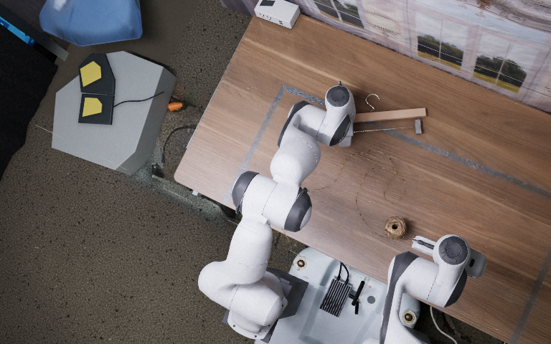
further back: the surface at (198, 14) or the surface at (407, 322)	the surface at (198, 14)
further back: the surface at (445, 327) or the white box at (290, 13)	the surface at (445, 327)
further back: the light brown bar at (397, 115) or the surface at (305, 171)	the light brown bar at (397, 115)
further back: the surface at (179, 5) or the surface at (429, 231)	the surface at (179, 5)
the surface at (113, 294) depth estimate	3.31 metres
